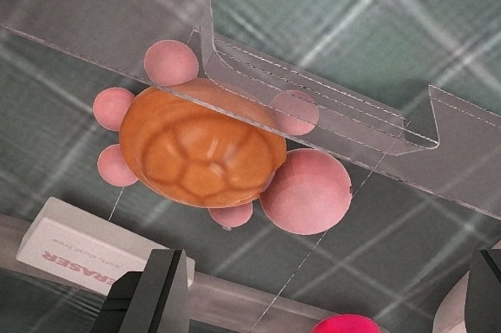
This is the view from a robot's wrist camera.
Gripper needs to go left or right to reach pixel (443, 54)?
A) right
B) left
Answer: A) right
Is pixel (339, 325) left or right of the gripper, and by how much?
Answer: right 1.5 centimetres
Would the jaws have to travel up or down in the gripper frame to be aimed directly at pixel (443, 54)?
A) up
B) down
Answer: A) up
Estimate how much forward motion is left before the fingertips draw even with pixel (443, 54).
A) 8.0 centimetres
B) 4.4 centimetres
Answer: A) 8.0 centimetres
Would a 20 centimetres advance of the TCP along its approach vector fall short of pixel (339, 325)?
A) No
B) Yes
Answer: A) No
